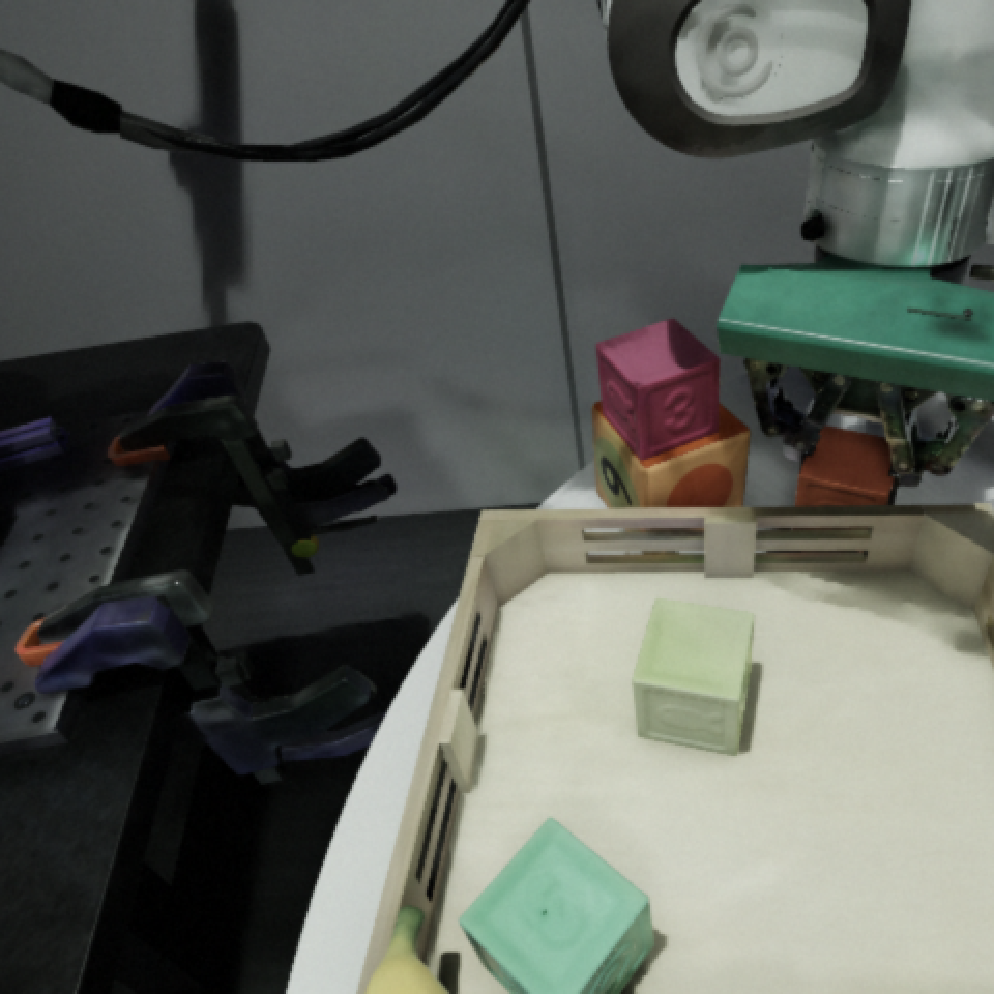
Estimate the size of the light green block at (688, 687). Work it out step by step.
Physical size ~ 7.3 cm
Edges: (679, 745), (703, 604)
Apparent size = sqrt((703 - 679)**2 + (745 - 604)**2) = 143 px
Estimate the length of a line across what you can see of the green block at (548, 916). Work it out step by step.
Physical size ~ 7.3 cm
Edges: (499, 873), (625, 985)
Apparent size = sqrt((625 - 499)**2 + (985 - 873)**2) = 169 px
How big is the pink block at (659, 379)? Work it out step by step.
Physical size ~ 7.3 cm
Edges: (642, 328), (681, 445)
Apparent size = sqrt((681 - 642)**2 + (445 - 328)**2) = 123 px
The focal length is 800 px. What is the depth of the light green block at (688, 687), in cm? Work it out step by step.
Distance from the camera = focal length * physical size / apparent size = 800 * 7.3 / 143 = 40.8 cm
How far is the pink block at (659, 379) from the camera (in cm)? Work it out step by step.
Distance from the camera = focal length * physical size / apparent size = 800 * 7.3 / 123 = 47.5 cm
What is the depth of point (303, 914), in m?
1.083
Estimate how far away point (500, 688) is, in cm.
45.0
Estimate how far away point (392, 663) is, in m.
1.379
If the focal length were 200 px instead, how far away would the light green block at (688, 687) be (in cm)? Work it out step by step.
Distance from the camera = focal length * physical size / apparent size = 200 * 7.3 / 143 = 10.2 cm
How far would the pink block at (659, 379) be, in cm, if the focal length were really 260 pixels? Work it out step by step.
Distance from the camera = focal length * physical size / apparent size = 260 * 7.3 / 123 = 15.4 cm
